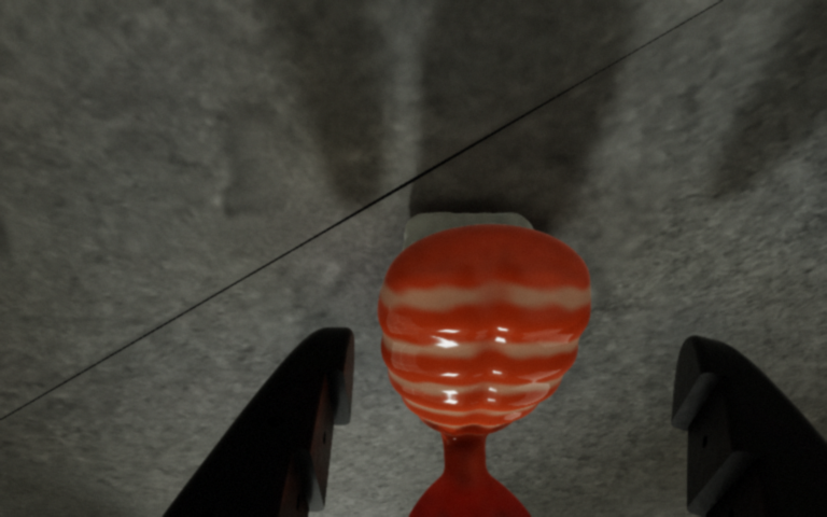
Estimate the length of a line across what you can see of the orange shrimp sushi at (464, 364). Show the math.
Real span ≈ 2.0 cm
Endpoints: (385, 364), (572, 364)
Span in the image = 572 − 385 = 187 px
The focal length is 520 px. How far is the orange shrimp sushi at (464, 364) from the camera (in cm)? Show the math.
Distance = focal length × real span ÷ span in the image = 520 × 2.0 ÷ 187 = 5.6 cm
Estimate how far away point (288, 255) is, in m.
0.075
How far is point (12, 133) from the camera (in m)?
0.061
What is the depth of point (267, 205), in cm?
6.9
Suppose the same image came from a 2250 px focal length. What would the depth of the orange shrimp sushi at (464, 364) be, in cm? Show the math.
Distance = focal length × real span ÷ span in the image = 2250 × 2.0 ÷ 187 = 24.1 cm
